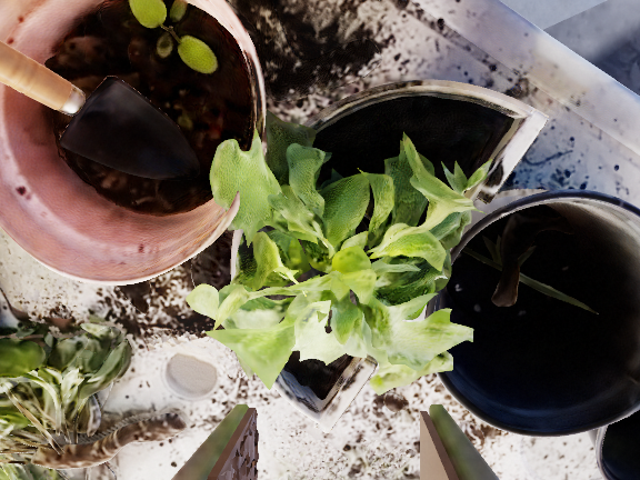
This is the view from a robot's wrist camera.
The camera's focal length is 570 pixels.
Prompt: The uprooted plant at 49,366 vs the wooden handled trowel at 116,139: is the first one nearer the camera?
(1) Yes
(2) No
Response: (2)

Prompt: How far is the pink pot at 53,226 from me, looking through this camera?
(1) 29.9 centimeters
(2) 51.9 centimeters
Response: (1)

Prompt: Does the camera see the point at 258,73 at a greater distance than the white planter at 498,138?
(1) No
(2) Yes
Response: (1)

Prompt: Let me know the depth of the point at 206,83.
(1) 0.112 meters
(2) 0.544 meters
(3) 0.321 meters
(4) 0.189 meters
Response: (3)

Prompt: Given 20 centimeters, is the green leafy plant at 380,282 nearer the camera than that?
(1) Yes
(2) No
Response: (2)

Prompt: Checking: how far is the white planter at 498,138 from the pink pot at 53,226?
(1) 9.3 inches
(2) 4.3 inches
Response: (1)

